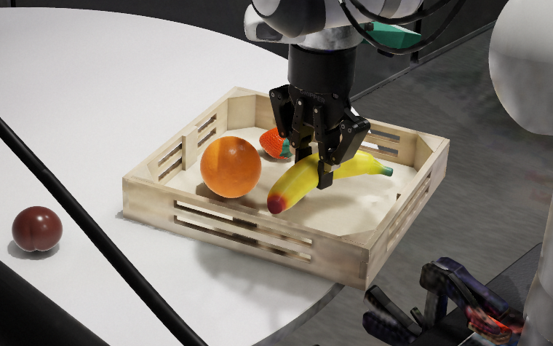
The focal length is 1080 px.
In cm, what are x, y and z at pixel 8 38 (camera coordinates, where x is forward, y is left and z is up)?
(168.2, 41.7, 20.8)

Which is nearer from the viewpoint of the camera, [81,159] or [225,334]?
[225,334]

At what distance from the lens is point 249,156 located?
4.114 feet

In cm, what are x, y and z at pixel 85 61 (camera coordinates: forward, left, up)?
(162.1, 28.6, 16.7)

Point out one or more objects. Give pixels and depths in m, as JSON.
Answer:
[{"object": "yellow banana", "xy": [307, 178], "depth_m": 1.228}, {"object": "orange fruit", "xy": [233, 170], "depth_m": 1.244}, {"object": "plum", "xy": [31, 222], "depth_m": 1.155}]

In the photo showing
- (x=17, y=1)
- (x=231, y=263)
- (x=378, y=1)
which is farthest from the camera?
(x=17, y=1)

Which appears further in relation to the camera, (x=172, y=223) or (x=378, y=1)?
(x=172, y=223)

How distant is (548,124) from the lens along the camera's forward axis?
2.233 feet

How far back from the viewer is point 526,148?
3.058 metres

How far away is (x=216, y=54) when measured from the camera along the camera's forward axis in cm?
166.4

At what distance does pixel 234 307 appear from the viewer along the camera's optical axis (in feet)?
3.640

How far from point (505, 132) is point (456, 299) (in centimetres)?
214.8

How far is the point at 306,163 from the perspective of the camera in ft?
4.068

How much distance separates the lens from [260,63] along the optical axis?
164.2 centimetres

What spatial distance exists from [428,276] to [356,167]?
9.11 inches

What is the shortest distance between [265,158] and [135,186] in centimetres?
21.5

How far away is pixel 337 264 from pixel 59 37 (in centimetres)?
75.0

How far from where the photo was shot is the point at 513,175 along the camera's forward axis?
2.914 m
